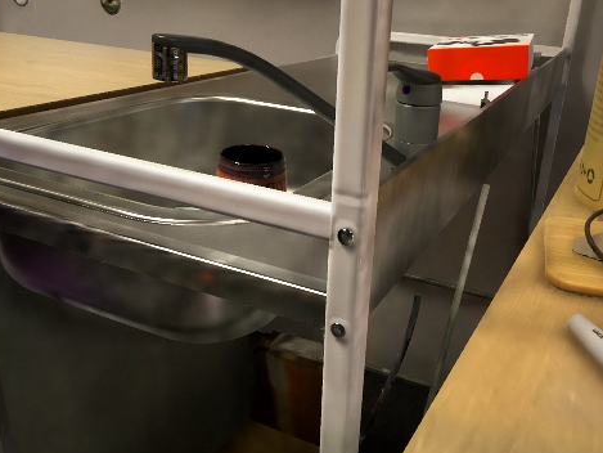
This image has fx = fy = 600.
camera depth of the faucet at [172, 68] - 0.395 m
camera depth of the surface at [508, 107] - 0.716 m
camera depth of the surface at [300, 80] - 1.094 m
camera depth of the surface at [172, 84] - 1.015 m
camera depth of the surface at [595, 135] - 0.493 m
